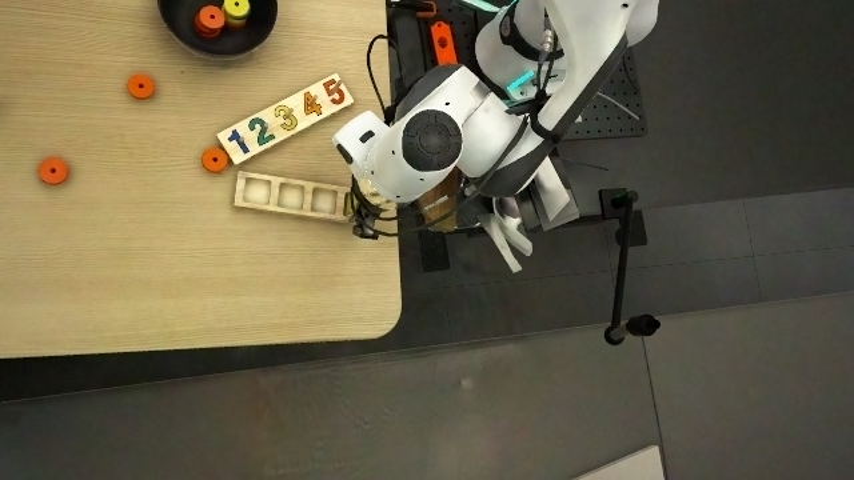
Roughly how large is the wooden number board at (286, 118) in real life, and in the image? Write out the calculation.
Actual span ≈ 21.8 cm
Edges: (225, 150), (346, 88)
Apparent span = √((346 − 225)² + (150 − 88)²) = 136 px
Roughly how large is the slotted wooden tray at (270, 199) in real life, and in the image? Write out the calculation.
Actual span ≈ 16.7 cm
Edges: (236, 189), (346, 204)
Apparent span = √((346 − 236)² + (204 − 189)²) = 111 px
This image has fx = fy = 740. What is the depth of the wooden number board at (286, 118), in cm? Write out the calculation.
Depth = focal length × actual span / apparent span = 740 × 21.8 / 136 = 118.6 cm
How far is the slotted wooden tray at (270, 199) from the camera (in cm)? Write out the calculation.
Depth = focal length × actual span / apparent span = 740 × 16.7 / 111 = 111.3 cm
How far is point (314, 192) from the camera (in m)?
1.14
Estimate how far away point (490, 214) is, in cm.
135.2
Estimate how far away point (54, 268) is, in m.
1.01
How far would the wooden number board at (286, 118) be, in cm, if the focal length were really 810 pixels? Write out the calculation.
Depth = focal length × actual span / apparent span = 810 × 21.8 / 136 = 129.8 cm
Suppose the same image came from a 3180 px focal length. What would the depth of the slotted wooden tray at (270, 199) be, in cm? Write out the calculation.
Depth = focal length × actual span / apparent span = 3180 × 16.7 / 111 = 478.4 cm
